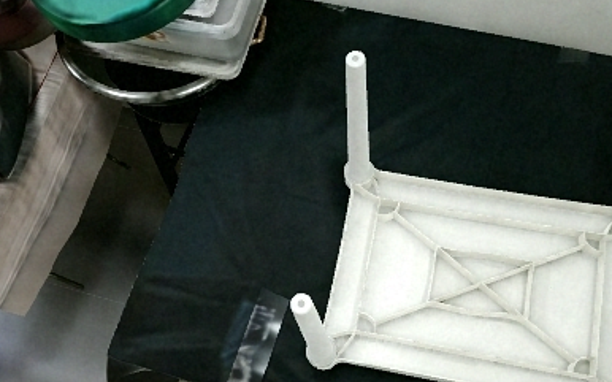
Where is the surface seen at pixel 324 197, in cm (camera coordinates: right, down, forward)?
(3.7, 1.3, 134.0)

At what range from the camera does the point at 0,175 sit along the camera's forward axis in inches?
55.11

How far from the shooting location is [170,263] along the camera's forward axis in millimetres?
1315

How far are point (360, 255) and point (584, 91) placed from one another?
0.588 m

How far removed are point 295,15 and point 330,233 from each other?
0.534 m

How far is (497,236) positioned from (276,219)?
43.7 centimetres

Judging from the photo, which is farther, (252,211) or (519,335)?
(252,211)

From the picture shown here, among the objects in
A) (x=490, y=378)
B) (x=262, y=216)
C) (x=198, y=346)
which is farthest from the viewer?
(x=262, y=216)

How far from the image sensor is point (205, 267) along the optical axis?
1.306 m

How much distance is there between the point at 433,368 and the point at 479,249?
9.78 inches

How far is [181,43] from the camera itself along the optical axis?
1.327 m

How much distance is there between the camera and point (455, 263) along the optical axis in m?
1.231

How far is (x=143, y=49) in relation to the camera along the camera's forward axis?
139.2 cm

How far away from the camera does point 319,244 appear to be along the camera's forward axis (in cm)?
130.2

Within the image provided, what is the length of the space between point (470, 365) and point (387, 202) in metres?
0.347

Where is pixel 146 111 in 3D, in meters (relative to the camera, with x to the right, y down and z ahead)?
(-0.362, -0.179, 1.499)

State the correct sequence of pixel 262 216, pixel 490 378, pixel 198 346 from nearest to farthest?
1. pixel 490 378
2. pixel 198 346
3. pixel 262 216

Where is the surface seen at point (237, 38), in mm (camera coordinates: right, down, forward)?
(-132, -291, 1274)

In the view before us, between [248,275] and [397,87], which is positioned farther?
[397,87]

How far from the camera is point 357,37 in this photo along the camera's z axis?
4.856ft

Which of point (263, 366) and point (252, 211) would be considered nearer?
point (263, 366)

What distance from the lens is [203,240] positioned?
1328 millimetres

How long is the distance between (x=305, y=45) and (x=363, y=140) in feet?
1.379
